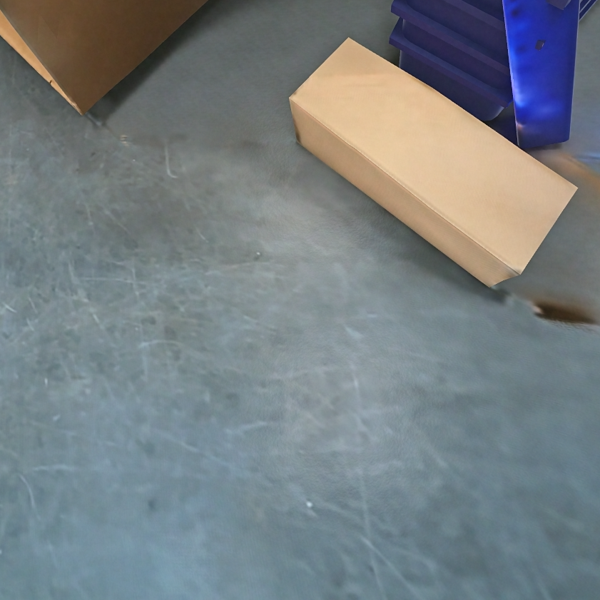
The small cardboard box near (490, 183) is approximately 10.0 cm in width.
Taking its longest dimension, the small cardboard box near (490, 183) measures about 21.4 cm.
